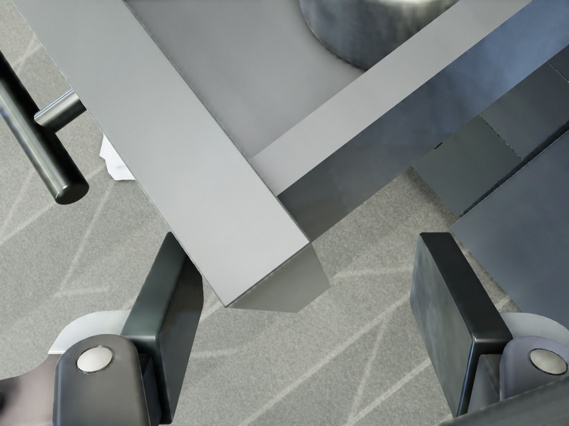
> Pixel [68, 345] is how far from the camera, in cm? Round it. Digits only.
8
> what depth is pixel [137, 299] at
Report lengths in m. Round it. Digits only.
0.09
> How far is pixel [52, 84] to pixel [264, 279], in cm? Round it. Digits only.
113
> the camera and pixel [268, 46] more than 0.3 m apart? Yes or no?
No
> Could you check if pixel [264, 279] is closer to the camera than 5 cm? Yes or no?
No
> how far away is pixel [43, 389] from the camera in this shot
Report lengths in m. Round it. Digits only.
0.07
